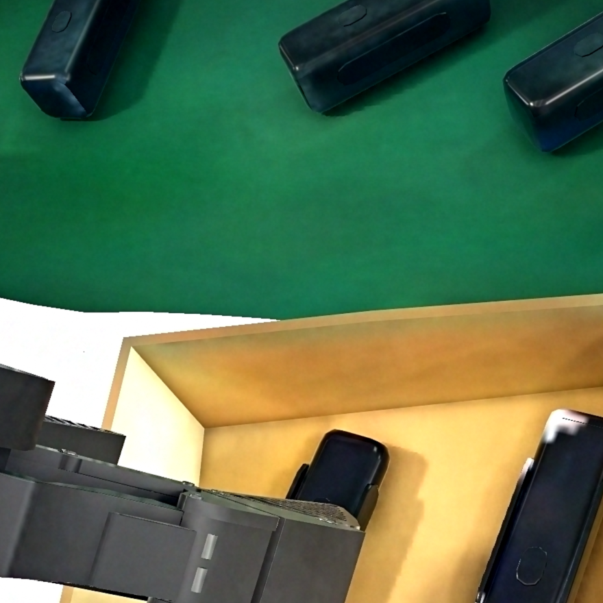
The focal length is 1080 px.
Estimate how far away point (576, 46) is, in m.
0.442
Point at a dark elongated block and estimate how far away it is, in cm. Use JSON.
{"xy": [560, 543], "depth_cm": 36.1}
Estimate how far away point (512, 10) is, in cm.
50.6
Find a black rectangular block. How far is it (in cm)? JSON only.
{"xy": [84, 61], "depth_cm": 53.5}
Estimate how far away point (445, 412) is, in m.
0.412
